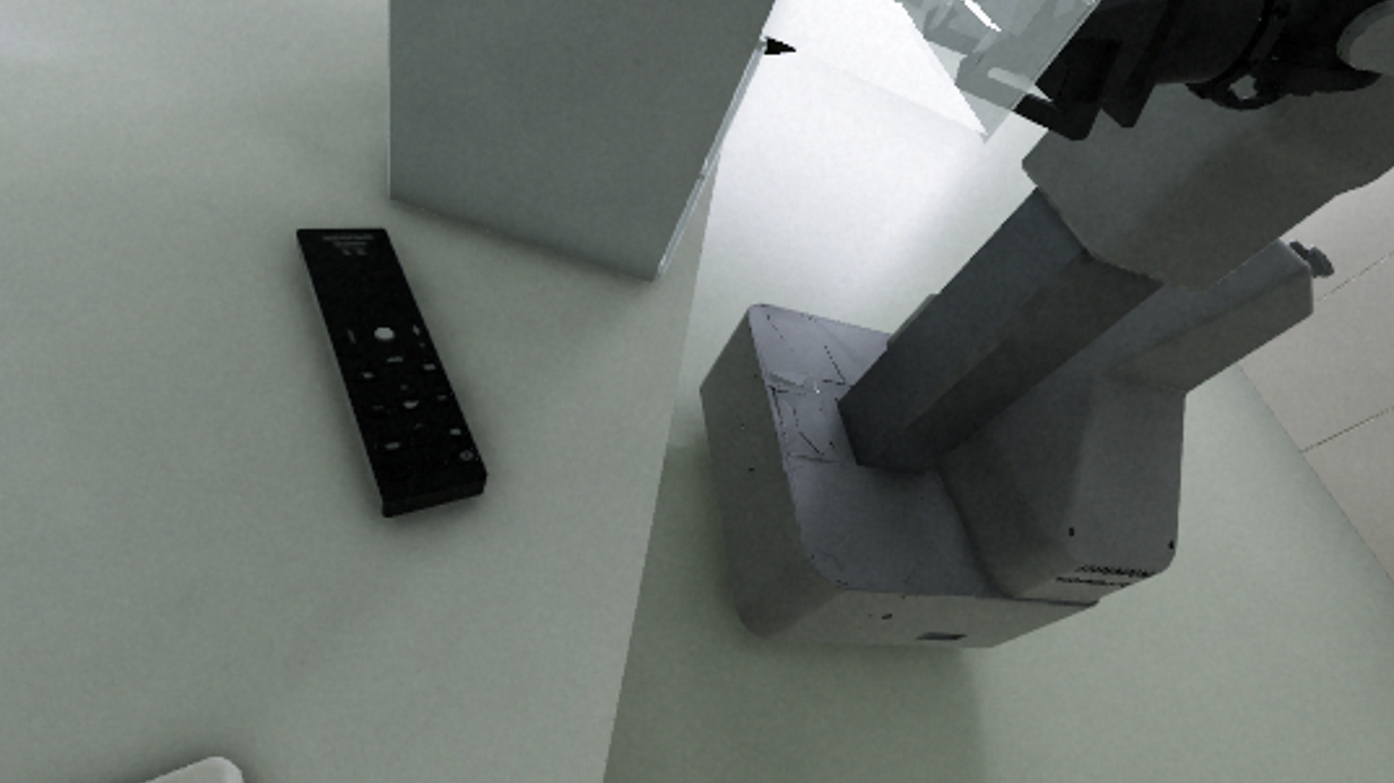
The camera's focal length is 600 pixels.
How much jaw opening does the black remote near (399,420) require, in mm? Roughly 41 mm.
For this image, determine the depth of the white plastic organizer. Answer in mm. Roughly 257 mm.
